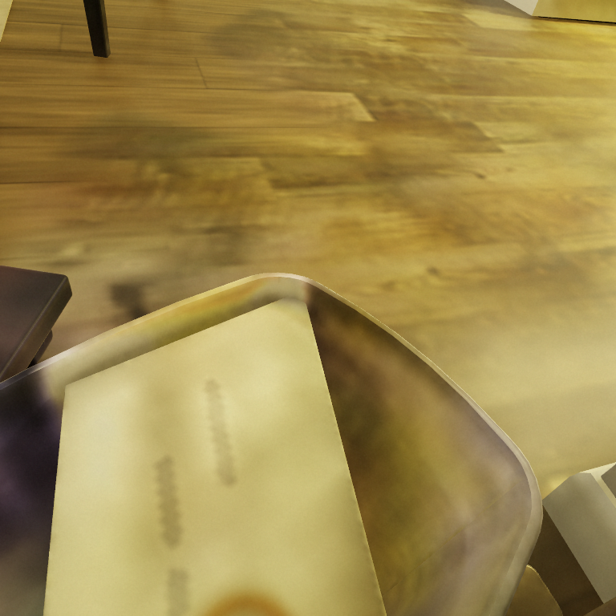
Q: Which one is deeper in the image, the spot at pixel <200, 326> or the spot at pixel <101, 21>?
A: spot at pixel <101, 21>
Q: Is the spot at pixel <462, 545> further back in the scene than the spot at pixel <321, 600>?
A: Yes
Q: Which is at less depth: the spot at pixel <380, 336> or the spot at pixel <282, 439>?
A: spot at pixel <282, 439>
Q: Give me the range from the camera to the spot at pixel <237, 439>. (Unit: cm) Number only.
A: 21.2
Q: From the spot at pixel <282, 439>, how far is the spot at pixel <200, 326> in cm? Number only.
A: 8.0
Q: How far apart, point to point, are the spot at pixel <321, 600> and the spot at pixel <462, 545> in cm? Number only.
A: 9.8
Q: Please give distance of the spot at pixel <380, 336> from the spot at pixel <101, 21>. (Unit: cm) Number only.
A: 116.1
